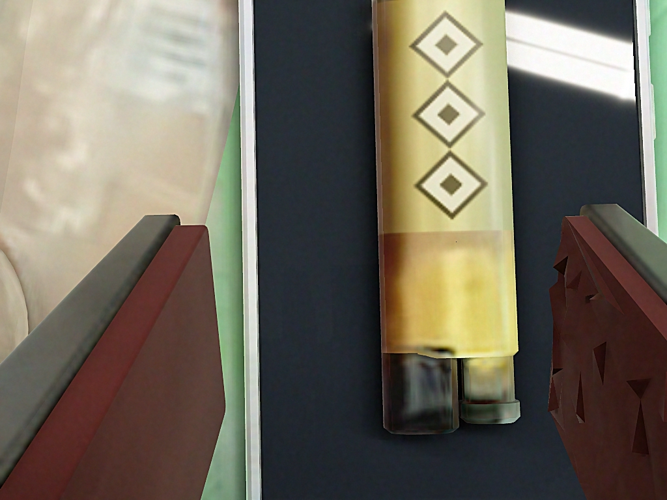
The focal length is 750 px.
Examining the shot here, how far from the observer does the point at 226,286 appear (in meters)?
0.152

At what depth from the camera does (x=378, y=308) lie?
14.0 centimetres

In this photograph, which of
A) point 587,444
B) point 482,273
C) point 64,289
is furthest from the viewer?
point 64,289

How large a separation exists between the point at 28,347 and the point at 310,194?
3.80 inches

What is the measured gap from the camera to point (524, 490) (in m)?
0.138

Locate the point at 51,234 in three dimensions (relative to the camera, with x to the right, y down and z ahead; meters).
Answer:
(-0.058, -0.003, 0.155)

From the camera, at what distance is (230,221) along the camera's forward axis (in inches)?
6.02

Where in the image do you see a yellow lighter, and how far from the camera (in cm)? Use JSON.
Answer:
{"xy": [441, 114], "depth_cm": 13.3}

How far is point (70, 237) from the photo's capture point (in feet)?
0.507

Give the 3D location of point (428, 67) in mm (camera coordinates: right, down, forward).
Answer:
(17, -32, 134)

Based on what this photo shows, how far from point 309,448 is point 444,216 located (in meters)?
0.049

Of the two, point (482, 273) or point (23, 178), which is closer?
point (482, 273)

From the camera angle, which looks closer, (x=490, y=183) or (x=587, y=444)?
(x=587, y=444)

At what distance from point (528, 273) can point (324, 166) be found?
0.141 ft

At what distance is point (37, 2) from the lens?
0.158m

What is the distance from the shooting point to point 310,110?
5.64 inches

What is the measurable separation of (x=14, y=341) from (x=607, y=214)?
0.107 metres

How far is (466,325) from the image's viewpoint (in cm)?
13.1
